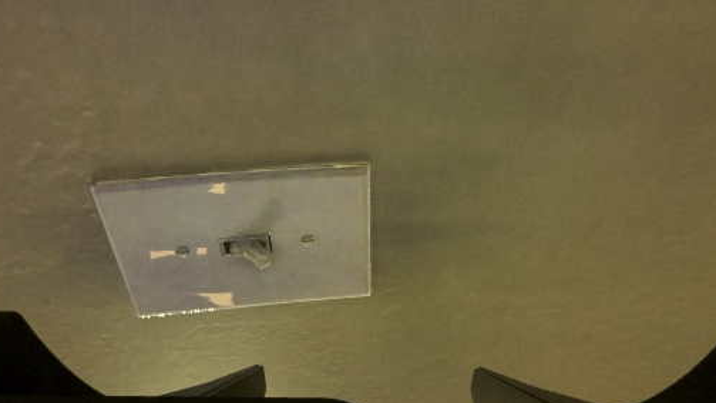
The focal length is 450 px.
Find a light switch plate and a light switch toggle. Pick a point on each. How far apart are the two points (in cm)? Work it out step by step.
Light switch plate: pixel (306, 254), depth: about 23.0 cm
Light switch toggle: pixel (259, 252), depth: about 21.4 cm
Difference across the image: about 2.0 cm
Depth difference = 23.0 - 21.4 = 1.6 cm
Straight-line distance = sqrt(difference across the image^2 + depth difference^2) = sqrt(2.0^2 + 1.6^2) = 2.6 cm
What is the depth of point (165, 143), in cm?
19.3
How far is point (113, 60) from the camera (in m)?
0.174
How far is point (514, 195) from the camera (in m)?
0.230
